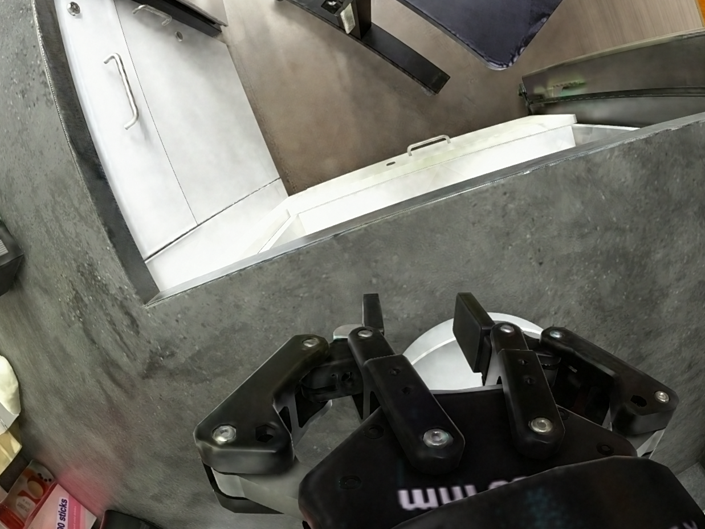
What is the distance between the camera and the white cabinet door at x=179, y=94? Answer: 56.1 cm
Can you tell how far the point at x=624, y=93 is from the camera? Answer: 49.4 cm
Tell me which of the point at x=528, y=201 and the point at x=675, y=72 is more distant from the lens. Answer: The point at x=675, y=72
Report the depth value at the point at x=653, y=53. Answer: 36.5 cm
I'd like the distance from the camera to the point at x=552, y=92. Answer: 76.2 cm
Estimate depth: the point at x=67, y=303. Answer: 32.9 cm
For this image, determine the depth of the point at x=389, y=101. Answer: 102.6 cm
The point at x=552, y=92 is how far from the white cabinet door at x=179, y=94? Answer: 85.0 cm
